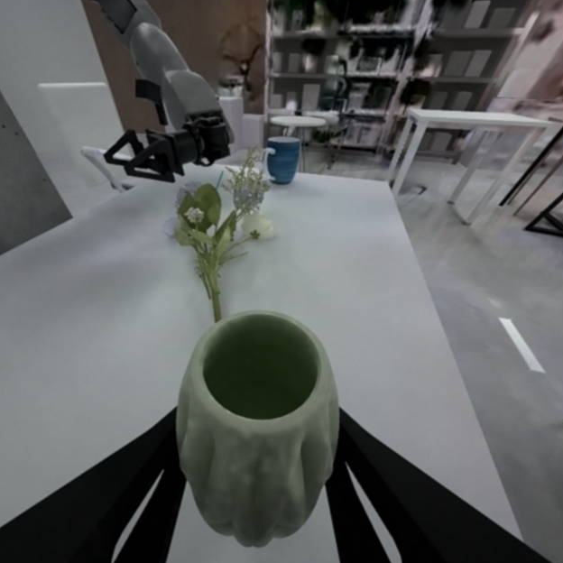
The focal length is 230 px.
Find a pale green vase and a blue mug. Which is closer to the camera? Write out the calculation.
Pale green vase: at (236, 444), depth: about 4.2 cm
Blue mug: at (281, 166), depth: about 52.7 cm
Compare the depths: 4.2 < 52.7
Closer: pale green vase
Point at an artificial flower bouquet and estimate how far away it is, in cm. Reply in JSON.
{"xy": [196, 200], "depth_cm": 29.4}
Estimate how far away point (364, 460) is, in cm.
5.9
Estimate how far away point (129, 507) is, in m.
0.051
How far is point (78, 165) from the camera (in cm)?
139.0
